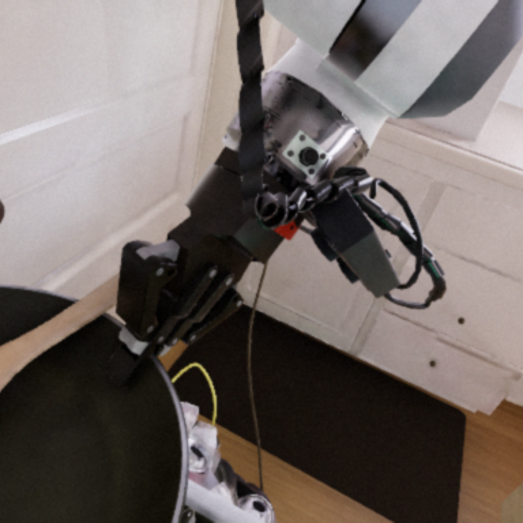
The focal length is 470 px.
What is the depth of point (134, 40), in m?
0.947
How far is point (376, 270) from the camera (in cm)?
28.7
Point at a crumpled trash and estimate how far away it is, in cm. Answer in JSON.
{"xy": [207, 436], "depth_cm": 63.5}
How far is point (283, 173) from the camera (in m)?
0.295
